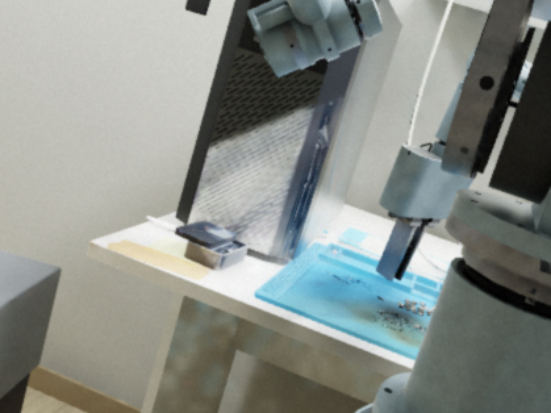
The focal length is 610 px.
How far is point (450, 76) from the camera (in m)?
1.341
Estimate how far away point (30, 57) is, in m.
1.544
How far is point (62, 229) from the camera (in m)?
1.589
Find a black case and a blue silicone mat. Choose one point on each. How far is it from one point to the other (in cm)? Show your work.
Black case: pixel (203, 250), depth ≈ 78.4 cm
Blue silicone mat: pixel (345, 312), depth ≈ 78.2 cm
Difference across the image ≈ 20.0 cm
Depth difference = 78.4 - 78.2 = 0.2 cm
Distance = √(difference across the image² + depth difference²) = √(20.0² + 0.2²) = 20.0 cm
